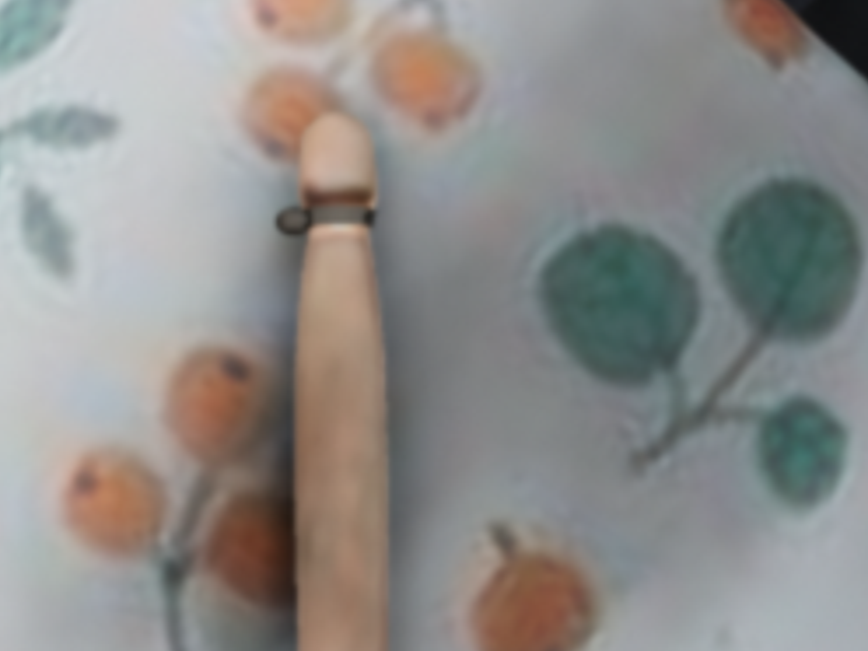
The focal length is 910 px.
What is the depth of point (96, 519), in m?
0.17
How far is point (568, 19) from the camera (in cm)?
16.4
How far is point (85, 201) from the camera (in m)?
0.17
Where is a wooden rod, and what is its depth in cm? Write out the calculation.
Location: (330, 355)
Opposite edges: (297, 526), (387, 523)
Size in the image = sqrt((387 - 297)**2 + (526 - 523)**2) = 90 px
Real size ~ 1.6 cm
Depth = focal length * real size / size in the image = 910 * 1.6 / 90 = 16.2 cm
